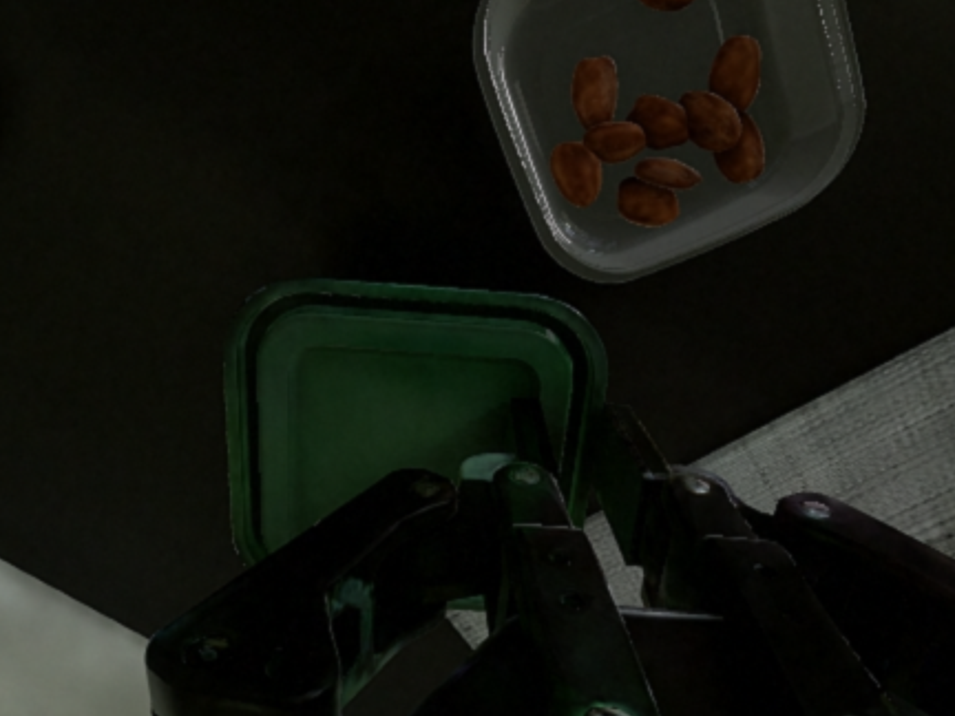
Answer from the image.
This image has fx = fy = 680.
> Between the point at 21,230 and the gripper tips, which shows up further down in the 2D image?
the gripper tips
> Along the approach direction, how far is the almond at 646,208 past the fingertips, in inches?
2.2
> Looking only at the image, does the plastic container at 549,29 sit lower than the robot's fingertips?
no
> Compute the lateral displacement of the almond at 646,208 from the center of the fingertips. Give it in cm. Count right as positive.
+2.9
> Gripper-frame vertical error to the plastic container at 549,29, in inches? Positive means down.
-3.8
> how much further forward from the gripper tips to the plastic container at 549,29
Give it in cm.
6.8
